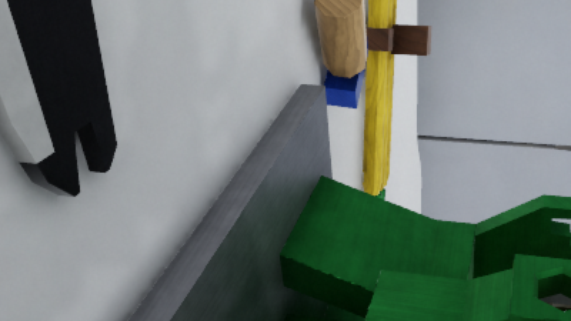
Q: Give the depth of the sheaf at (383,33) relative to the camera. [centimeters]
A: Close to 36.6 centimeters.
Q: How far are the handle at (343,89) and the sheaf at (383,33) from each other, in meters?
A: It comes to 0.082 meters.
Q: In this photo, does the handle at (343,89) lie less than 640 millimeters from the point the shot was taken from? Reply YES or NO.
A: YES.
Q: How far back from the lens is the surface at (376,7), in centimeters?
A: About 36.7 centimeters from the camera.
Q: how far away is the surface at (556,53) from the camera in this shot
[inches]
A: The surface at (556,53) sits about 21.0 inches away.
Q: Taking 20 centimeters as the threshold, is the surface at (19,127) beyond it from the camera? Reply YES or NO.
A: NO.
